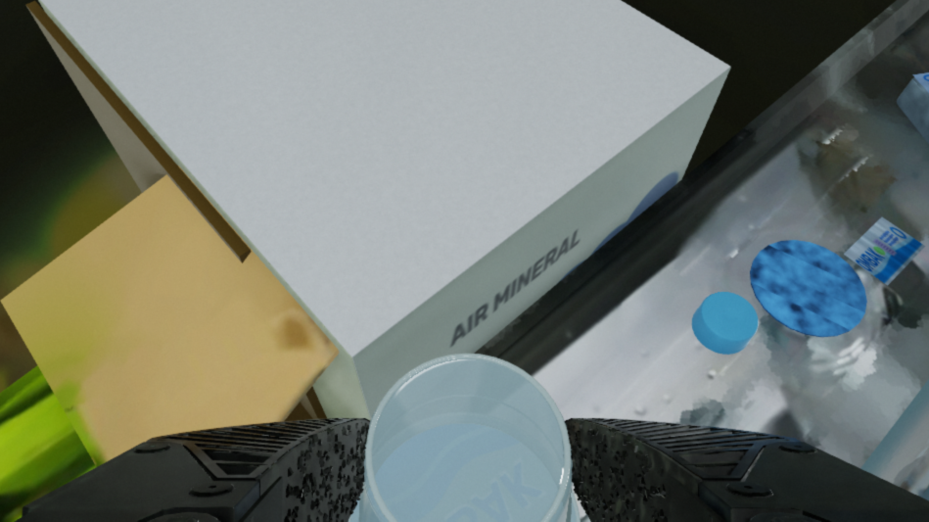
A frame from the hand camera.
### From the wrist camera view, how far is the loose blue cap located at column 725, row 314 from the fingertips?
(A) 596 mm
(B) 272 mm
(B)

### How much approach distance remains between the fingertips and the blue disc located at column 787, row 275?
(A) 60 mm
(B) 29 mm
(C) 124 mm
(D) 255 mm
(D)

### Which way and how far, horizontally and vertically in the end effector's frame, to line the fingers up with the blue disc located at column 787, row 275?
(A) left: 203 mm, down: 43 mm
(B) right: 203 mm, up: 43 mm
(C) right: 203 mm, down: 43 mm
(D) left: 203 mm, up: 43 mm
(B)

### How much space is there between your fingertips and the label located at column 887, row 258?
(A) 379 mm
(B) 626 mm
(A)

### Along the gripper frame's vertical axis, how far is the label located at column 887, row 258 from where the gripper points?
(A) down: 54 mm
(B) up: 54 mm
(B)

